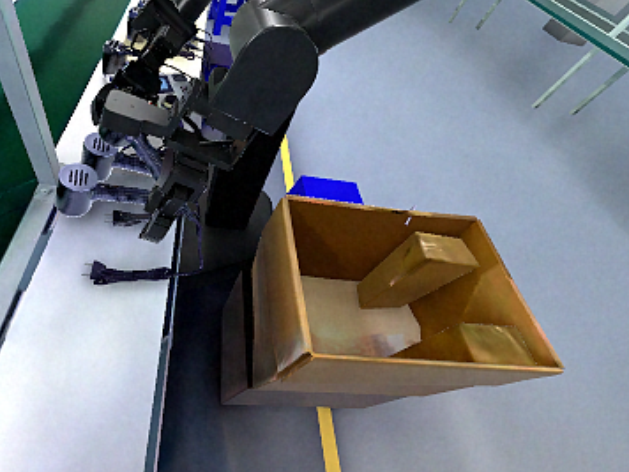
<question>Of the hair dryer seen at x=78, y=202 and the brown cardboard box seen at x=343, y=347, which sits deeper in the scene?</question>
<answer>the brown cardboard box</answer>
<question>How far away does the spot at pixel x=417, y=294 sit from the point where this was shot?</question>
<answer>1111 mm</answer>
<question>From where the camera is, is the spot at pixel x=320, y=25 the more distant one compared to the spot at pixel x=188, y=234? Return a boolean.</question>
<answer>false</answer>
